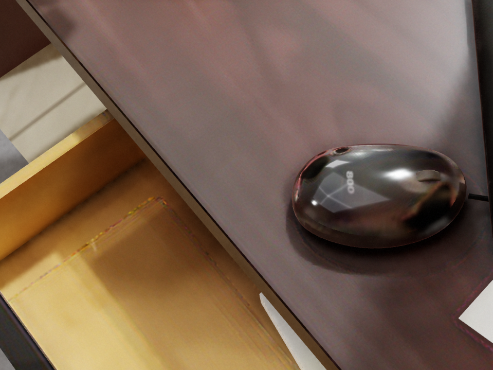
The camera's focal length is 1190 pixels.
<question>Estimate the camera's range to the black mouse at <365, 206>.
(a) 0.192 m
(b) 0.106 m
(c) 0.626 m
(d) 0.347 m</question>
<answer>(c) 0.626 m</answer>
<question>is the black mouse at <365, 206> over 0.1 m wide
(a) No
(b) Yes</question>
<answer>(a) No</answer>
